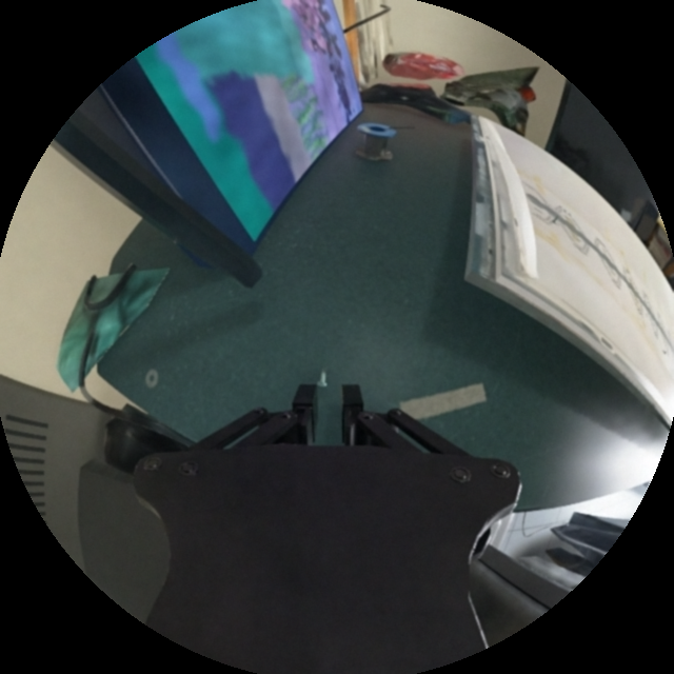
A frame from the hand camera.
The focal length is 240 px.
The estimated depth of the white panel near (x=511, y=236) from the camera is 4 inches.
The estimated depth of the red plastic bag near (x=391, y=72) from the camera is 11 inches.
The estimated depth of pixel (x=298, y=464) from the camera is 2 inches.
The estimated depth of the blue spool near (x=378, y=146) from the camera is 8 inches.
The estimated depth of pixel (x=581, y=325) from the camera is 3 inches.
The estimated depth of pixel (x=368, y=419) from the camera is 3 inches.
